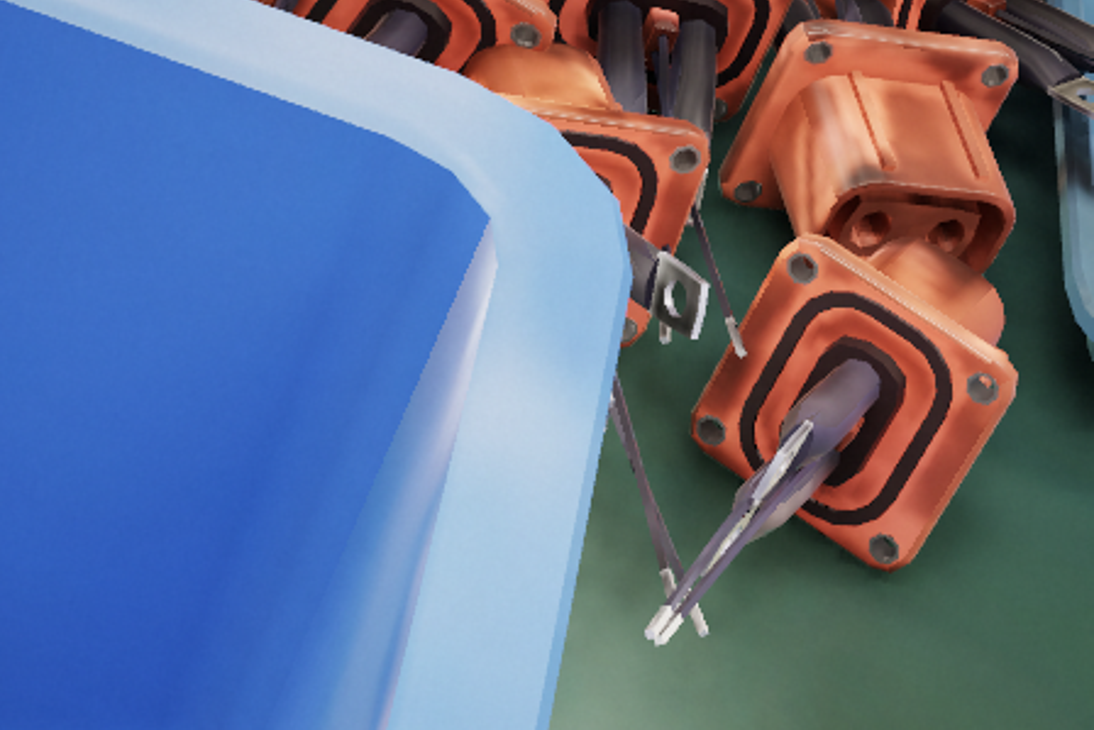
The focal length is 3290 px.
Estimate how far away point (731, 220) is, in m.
0.525
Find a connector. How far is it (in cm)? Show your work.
Pixel: (846, 360)
Opposite edges: (703, 392), (935, 522)
Span in pixels = sqrt((935 - 703)^2 + (522 - 392)^2) = 266 px
Real span ≈ 3.8 cm
Distance from the camera = focal length * real span / span in pixels = 3290 * 3.8 / 266 = 47.0 cm
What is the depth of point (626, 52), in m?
0.509
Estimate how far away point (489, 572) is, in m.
0.215
